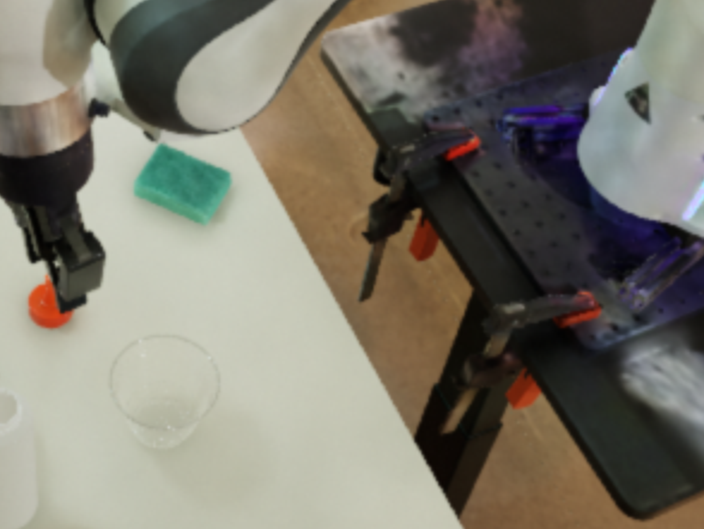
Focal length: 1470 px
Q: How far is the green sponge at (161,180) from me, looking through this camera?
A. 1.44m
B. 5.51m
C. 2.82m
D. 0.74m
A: A
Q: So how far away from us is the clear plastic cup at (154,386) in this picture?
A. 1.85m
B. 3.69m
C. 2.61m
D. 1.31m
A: D
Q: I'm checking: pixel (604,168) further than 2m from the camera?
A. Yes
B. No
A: B
